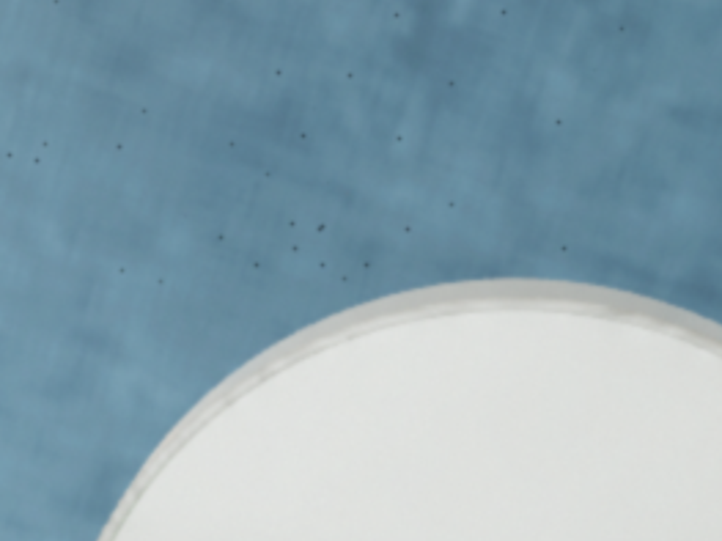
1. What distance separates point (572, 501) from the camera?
Approx. 14.3 centimetres.
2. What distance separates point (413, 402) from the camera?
Approx. 14.2 centimetres.
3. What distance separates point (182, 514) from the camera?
Approx. 14.6 centimetres.
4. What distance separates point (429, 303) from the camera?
Approx. 14.1 centimetres.
